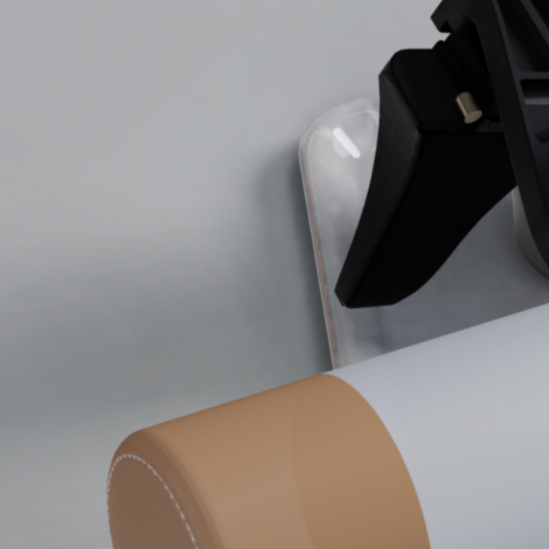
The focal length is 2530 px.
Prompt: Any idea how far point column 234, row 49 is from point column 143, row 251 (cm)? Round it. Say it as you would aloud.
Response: ten centimetres

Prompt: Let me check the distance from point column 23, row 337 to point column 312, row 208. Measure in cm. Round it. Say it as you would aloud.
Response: nine centimetres

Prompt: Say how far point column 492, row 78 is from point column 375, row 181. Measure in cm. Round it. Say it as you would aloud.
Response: five centimetres

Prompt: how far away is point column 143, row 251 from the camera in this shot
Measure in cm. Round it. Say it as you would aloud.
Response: seventy-five centimetres

